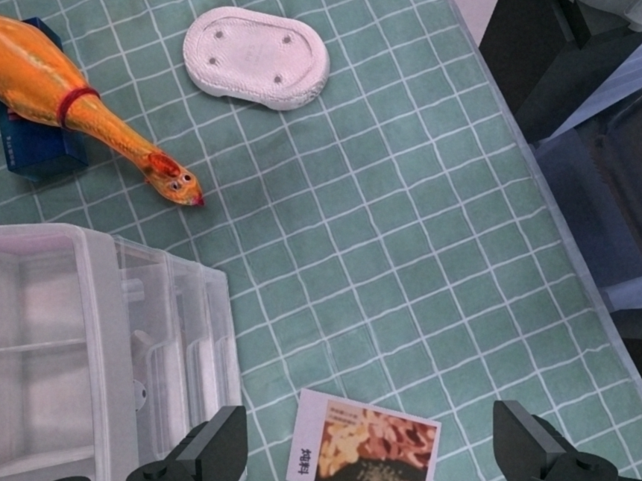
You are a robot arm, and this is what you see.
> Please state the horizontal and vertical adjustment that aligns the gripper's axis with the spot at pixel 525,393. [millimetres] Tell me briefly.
Go 161 mm right and 89 mm down.
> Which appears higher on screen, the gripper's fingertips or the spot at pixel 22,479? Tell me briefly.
The gripper's fingertips are higher in the image.
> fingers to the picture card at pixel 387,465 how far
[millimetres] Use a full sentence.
Right now, the picture card is 290 mm from the gripper tips.
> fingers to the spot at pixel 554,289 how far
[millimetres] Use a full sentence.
Right now, the spot at pixel 554,289 is 342 mm from the gripper tips.
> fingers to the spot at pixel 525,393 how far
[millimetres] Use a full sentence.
Right now, the spot at pixel 525,393 is 318 mm from the gripper tips.
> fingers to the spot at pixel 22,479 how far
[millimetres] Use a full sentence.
Right now, the spot at pixel 22,479 is 216 mm from the gripper tips.
